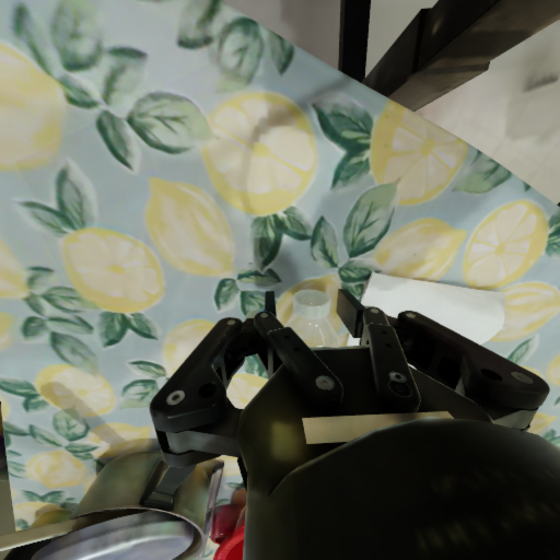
What is the depth value of point (513, 70)? -> 28.7 inches
Please determine whether point (249, 84) is closer to the camera than point (266, 411). -> no
If you measured straight from point (284, 281) to point (310, 179) with a ruler, what would you get? -> 3.3 inches
Identify whichever of point (310, 179) and point (284, 281) lies farther from the camera. -> point (284, 281)
